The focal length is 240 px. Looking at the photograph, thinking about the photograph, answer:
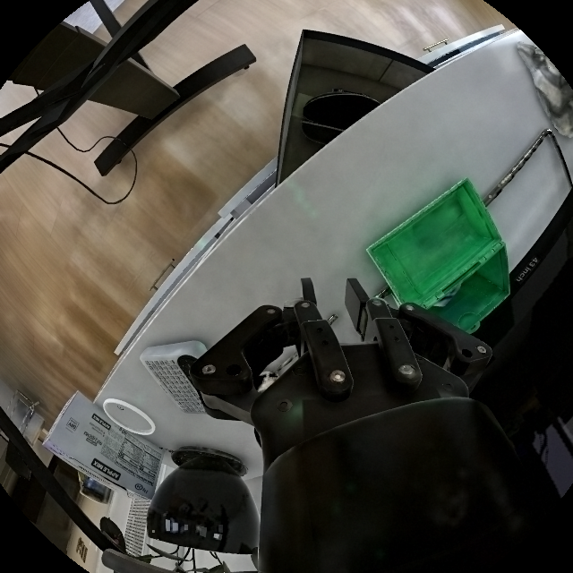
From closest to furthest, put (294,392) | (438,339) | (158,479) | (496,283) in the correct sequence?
1. (294,392)
2. (438,339)
3. (496,283)
4. (158,479)

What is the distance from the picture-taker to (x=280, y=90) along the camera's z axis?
61.1 centimetres

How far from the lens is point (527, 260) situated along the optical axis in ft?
0.670

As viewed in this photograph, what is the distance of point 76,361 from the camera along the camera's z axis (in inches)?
43.06

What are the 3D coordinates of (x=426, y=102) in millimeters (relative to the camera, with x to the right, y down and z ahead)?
(146, -192, 167)

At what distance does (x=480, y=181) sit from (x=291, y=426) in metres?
0.322

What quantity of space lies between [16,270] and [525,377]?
2.009 m

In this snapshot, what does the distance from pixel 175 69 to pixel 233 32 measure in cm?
24.3

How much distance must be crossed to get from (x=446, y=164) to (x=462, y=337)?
211mm

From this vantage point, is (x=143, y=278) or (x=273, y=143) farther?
(x=143, y=278)

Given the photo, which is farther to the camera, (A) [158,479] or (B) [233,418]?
(A) [158,479]

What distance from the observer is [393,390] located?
0.073m

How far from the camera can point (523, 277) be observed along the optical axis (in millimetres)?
201

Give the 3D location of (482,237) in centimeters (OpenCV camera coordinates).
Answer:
(22.2, -5.6, 20.5)

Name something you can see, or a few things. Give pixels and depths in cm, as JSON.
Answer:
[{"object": "round tub lid", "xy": [129, 414], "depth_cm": 35.9}, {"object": "cardboard box", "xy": [74, 435], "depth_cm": 26.5}, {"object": "potted plant", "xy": [224, 503], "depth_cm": 29.3}, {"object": "green container", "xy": [468, 236], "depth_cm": 21.5}]

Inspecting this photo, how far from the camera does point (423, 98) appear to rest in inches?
6.50

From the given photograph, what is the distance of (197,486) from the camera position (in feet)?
1.020

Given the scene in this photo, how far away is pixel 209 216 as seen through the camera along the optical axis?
2.609 feet
